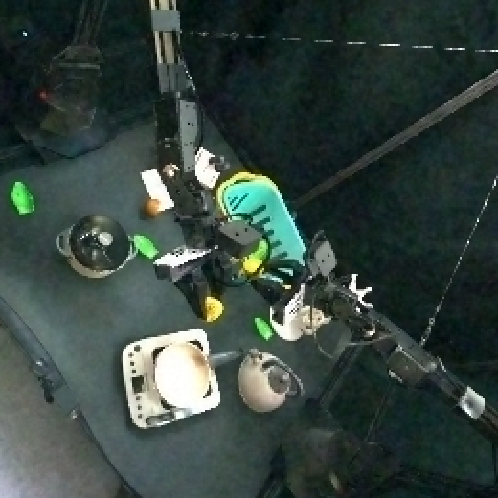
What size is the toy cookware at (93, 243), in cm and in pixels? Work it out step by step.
Actual size ≈ 11.0 cm
Edge pixels: (69, 243), (130, 243)
Size in pixels = 130 - 69 = 61 px
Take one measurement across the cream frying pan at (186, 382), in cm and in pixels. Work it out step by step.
Actual size ≈ 10.5 cm
Edge pixels: (169, 344), (209, 380)
Size in pixels = sqrt((209 - 169)^2 + (380 - 344)^2) = 54 px
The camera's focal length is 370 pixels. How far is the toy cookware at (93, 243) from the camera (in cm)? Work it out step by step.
Depth = focal length * actual size / size in pixels = 370 * 11.0 / 61 = 66.7 cm
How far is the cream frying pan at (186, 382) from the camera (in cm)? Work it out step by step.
Depth = focal length * actual size / size in pixels = 370 * 10.5 / 54 = 71.9 cm
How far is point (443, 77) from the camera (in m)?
0.70
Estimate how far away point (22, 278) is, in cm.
65.4
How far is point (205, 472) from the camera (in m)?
0.71
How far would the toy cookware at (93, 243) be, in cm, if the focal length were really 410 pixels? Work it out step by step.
Depth = focal length * actual size / size in pixels = 410 * 11.0 / 61 = 73.9 cm
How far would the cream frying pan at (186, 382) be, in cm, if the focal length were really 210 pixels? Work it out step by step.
Depth = focal length * actual size / size in pixels = 210 * 10.5 / 54 = 40.8 cm
